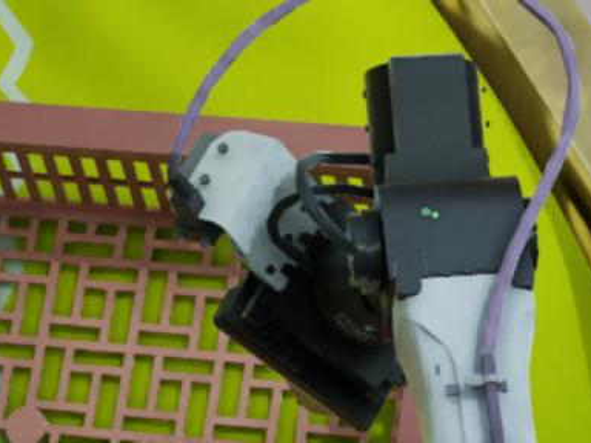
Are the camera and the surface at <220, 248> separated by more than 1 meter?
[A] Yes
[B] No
A
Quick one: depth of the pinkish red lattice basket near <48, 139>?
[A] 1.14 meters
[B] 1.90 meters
B
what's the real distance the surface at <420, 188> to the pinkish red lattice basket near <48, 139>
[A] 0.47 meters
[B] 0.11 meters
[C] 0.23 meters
A
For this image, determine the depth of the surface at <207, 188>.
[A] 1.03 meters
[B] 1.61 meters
B
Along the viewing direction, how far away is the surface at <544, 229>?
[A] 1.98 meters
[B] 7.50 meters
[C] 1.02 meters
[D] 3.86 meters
A
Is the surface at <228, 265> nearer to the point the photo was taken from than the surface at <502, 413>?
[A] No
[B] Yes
A
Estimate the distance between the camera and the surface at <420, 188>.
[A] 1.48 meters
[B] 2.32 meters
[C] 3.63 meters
A
